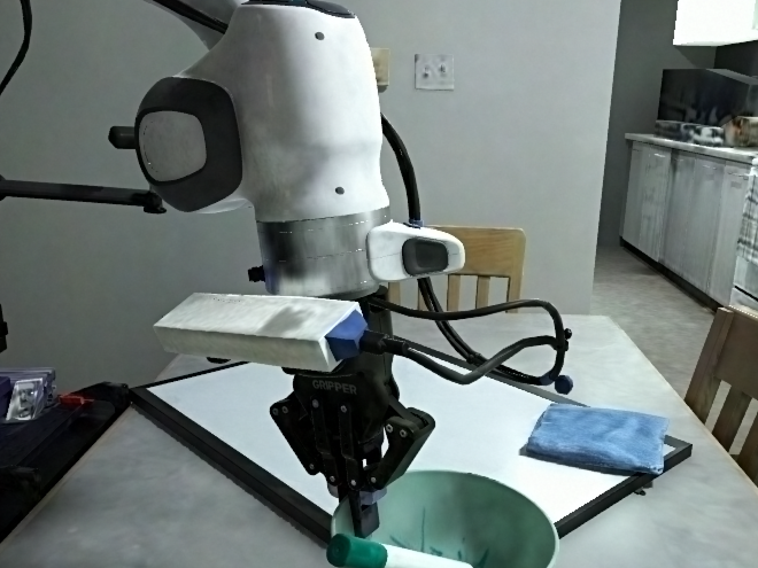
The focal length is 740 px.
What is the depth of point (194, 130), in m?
0.45
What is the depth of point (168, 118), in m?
0.46
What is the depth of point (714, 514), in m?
0.75
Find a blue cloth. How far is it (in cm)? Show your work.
Location: (606, 428)
Edge pixels: (534, 427), (663, 445)
Apparent size = √((663 - 534)² + (445 - 427)²) = 130 px
True size ≈ 14.9 cm
Depth = focal length × true size / apparent size = 740 × 14.9 / 130 = 84.8 cm
